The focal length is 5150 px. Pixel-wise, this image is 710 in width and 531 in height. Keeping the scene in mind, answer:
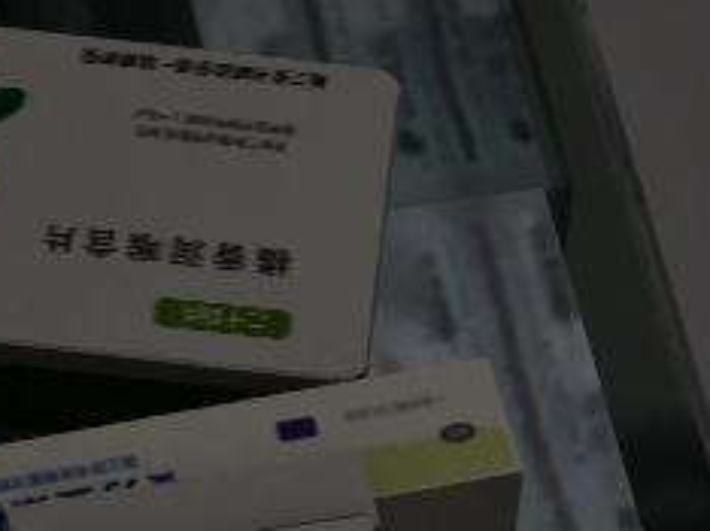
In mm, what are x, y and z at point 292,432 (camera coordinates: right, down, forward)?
(-16, 44, 1354)

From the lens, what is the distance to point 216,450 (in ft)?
4.429

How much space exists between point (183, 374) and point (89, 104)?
3.51 inches

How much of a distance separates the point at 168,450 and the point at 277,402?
3.3 centimetres

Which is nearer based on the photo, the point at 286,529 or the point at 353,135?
the point at 286,529

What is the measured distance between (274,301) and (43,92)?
0.306ft

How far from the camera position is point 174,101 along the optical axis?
4.643 feet

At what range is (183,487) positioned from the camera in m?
1.309

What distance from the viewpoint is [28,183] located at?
54.99 inches

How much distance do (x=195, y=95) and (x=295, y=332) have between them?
83mm

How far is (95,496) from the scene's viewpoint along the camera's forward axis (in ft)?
4.285

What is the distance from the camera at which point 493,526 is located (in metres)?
1.370

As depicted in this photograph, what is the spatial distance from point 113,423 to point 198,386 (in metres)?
0.032

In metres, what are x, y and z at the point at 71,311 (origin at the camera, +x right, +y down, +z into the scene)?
(-0.076, 0.012, 1.373)

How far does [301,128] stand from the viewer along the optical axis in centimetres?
141.2

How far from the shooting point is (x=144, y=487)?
130.8cm

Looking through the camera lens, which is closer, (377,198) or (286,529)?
(286,529)

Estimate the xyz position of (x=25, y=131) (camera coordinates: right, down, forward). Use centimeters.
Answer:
(-9.0, -3.7, 140.7)

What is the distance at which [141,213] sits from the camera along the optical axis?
4.569ft
